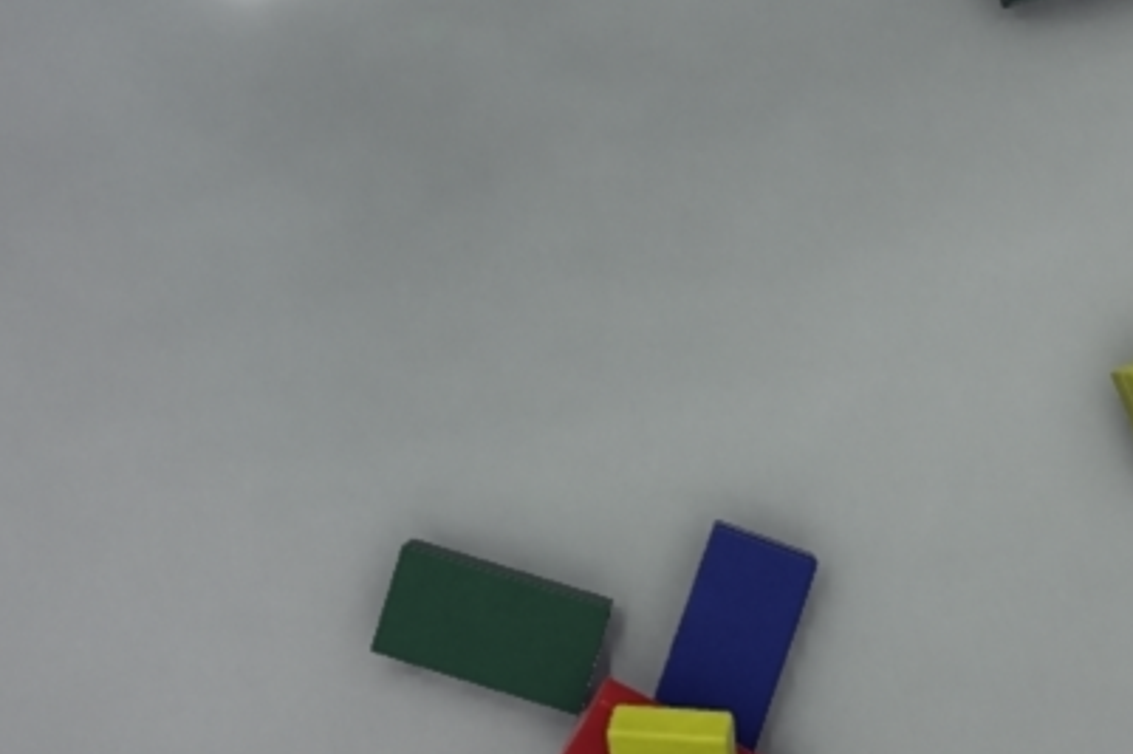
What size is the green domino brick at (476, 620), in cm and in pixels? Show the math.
Actual size ≈ 4.2 cm
Endpoints: (387, 593), (597, 657)
Size in pixels = sqrt((597 - 387)^2 + (657 - 593)^2) = 220 px
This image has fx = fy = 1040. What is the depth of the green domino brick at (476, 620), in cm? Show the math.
Depth = focal length * actual size / size in pixels = 1040 * 4.2 / 220 = 19.9 cm
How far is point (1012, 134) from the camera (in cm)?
21.1
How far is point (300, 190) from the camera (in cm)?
21.3
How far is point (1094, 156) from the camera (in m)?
0.210
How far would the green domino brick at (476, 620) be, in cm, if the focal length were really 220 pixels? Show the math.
Depth = focal length * actual size / size in pixels = 220 * 4.2 / 220 = 4.2 cm
